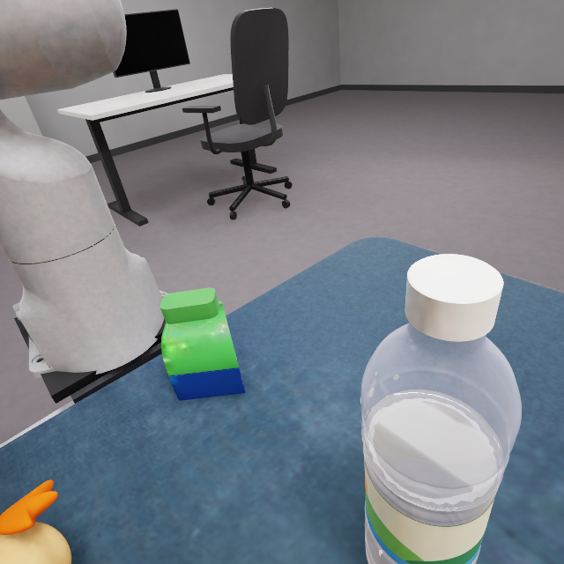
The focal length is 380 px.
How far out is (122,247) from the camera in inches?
17.22

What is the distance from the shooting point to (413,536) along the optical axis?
0.177 m

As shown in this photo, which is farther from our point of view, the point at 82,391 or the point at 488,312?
the point at 82,391

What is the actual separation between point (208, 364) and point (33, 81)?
0.284 m

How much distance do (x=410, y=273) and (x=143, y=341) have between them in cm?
39.0

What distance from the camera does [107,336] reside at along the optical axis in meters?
0.428

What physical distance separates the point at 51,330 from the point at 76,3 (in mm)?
304

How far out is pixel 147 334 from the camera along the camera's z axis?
1.517 ft

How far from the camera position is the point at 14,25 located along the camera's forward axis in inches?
11.09

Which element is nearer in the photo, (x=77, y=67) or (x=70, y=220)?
(x=77, y=67)

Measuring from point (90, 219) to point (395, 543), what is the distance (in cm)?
36.9

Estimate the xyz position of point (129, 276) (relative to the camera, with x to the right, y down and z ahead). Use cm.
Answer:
(-17.6, -0.7, 44.2)

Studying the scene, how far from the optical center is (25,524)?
21.0 centimetres

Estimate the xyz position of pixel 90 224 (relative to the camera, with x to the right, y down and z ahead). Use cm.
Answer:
(-19.2, -5.8, 38.5)

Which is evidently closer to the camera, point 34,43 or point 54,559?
point 54,559

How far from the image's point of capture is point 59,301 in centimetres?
39.7

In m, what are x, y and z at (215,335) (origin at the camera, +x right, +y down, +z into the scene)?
(-0.064, 0.051, 0.366)

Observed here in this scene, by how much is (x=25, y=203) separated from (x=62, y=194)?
0.031 meters

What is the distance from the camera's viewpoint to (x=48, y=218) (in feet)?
1.165

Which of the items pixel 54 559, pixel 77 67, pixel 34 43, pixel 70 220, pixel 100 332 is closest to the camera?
pixel 54 559

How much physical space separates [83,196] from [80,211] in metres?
0.015

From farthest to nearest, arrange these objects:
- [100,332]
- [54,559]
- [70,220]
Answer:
[100,332], [70,220], [54,559]

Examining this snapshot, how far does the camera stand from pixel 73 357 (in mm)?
429
